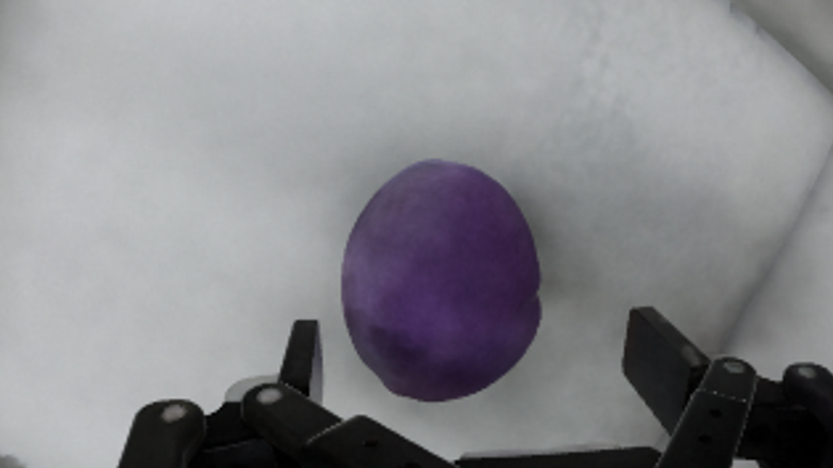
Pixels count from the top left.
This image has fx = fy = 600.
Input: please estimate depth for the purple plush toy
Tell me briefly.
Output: The distance from the camera to the purple plush toy is 0.173 meters.
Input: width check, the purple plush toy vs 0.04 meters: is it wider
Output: yes
